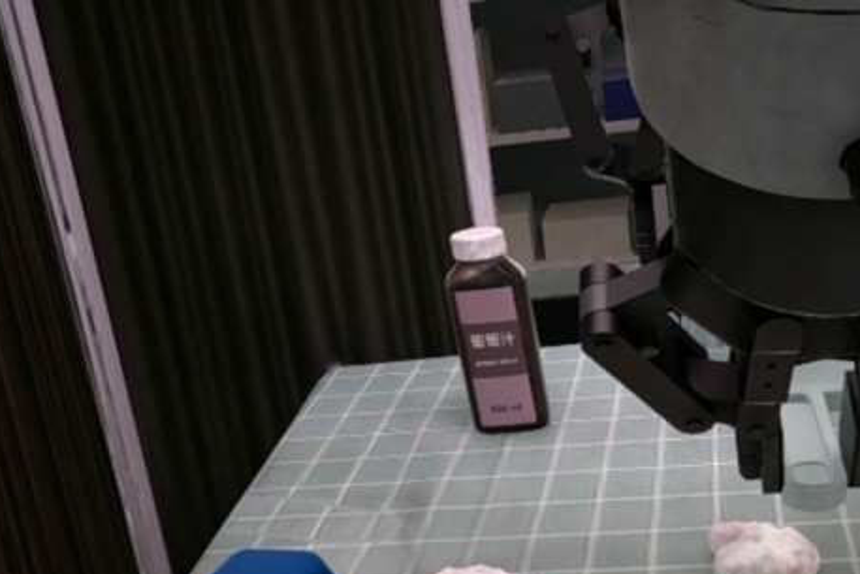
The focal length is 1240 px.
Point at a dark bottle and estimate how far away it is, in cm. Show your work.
Pixel: (509, 381)
Edge pixels: (481, 259), (515, 432)
Apparent size = sqrt((515 - 481)^2 + (432 - 259)^2) = 176 px
Real size: about 13.9 cm
Distance from the camera = focal length * real size / apparent size = 1240 * 13.9 / 176 = 97.9 cm
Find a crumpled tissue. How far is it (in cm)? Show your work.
Pixel: (740, 552)
Edge pixels: (715, 556), (820, 556)
Apparent size = 820 - 715 = 105 px
Real size: about 5.8 cm
Distance from the camera = focal length * real size / apparent size = 1240 * 5.8 / 105 = 68.5 cm
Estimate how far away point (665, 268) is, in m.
0.32
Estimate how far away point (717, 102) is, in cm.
23.1
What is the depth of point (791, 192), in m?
0.24
